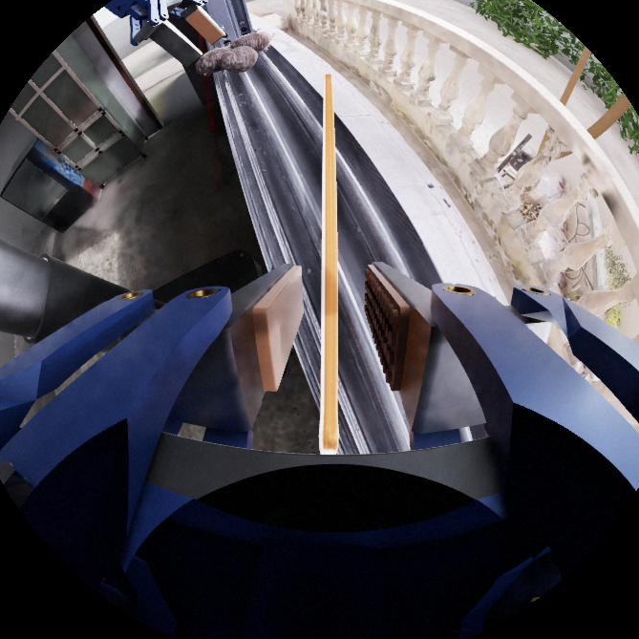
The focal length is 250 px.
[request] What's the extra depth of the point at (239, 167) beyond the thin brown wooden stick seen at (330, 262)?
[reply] 2.5 cm.
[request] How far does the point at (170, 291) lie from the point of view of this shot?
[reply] 85.3 cm.
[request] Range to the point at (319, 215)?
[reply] 15.0 cm.
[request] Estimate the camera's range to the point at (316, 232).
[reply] 12.6 cm.
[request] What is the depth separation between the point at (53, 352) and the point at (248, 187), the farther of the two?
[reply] 13.0 cm.
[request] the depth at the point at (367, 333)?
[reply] 11.7 cm.
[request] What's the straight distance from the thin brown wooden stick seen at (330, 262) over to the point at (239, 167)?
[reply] 9.8 cm.
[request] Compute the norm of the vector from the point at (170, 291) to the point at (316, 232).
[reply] 92.6 cm.
